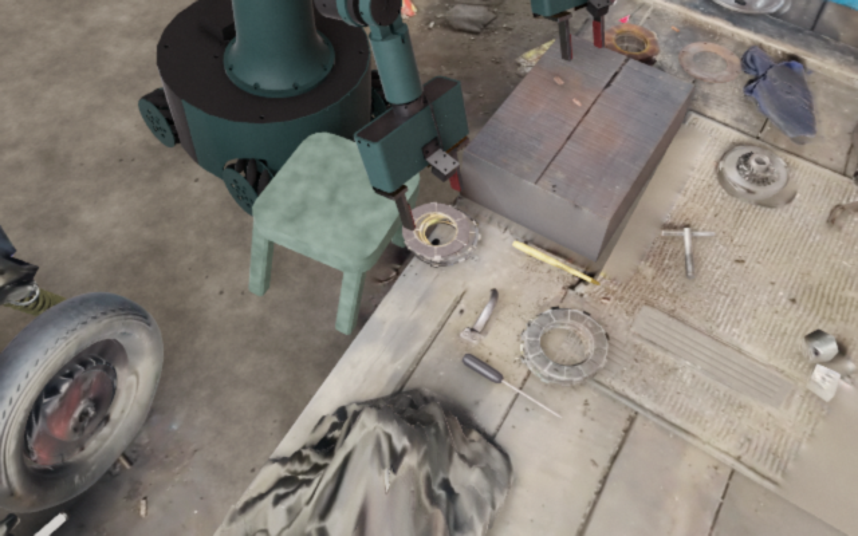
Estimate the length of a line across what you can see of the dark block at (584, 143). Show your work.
True size ≈ 24.3 cm
Edges: (502, 102), (650, 176)
Apparent size = √((650 - 502)² + (176 - 102)²) = 165 px
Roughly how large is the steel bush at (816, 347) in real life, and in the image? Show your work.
True size ≈ 4.6 cm
Edges: (804, 357), (833, 336)
Apparent size = √((833 - 804)² + (357 - 336)²) = 36 px
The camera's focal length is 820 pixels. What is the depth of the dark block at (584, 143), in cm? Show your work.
Depth = focal length × true size / apparent size = 820 × 24.3 / 165 = 120.8 cm
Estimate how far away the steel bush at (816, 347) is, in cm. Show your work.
Depth = focal length × true size / apparent size = 820 × 4.6 / 36 = 104.8 cm
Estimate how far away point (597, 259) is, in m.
1.168
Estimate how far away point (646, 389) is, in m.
1.054
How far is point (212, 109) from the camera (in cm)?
176.5
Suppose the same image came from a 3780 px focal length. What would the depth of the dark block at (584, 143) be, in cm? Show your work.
Depth = focal length × true size / apparent size = 3780 × 24.3 / 165 = 556.7 cm
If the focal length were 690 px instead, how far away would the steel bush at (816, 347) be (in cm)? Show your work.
Depth = focal length × true size / apparent size = 690 × 4.6 / 36 = 88.2 cm
